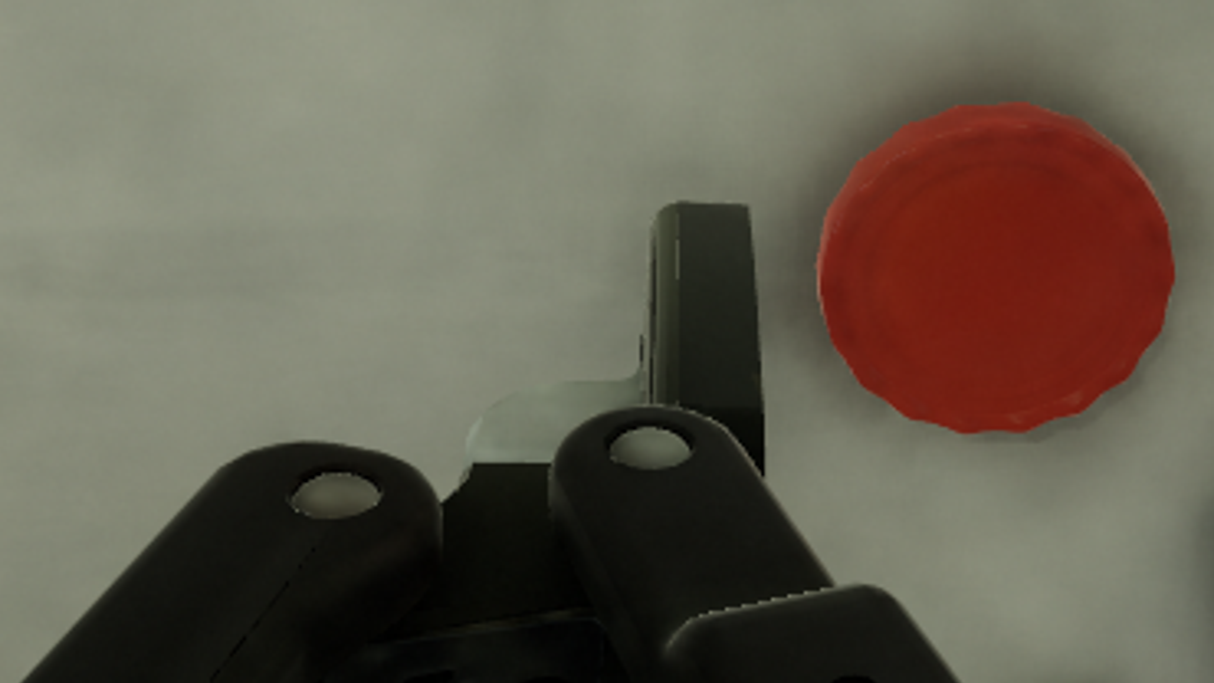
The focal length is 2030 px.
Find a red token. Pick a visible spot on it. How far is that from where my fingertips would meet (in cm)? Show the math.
Where the fingertips would meet: at (1014, 317), depth ≈ 17.0 cm
Red token: at (920, 290), depth ≈ 18.7 cm
Forward = object depth - fingertip depth = 18.7 - 17.0 = 1.7 cm
Right of the fingertips ≈ -0.5 cm
Down from the fingertips ≈ 0.0 cm
Straight-line distance = √(forward² + right² + down²) = √(1.7² + (-0.5)² + 0.0²) = 1.8 cm
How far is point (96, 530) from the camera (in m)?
0.205
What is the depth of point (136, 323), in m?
0.196
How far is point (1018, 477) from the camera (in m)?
0.201
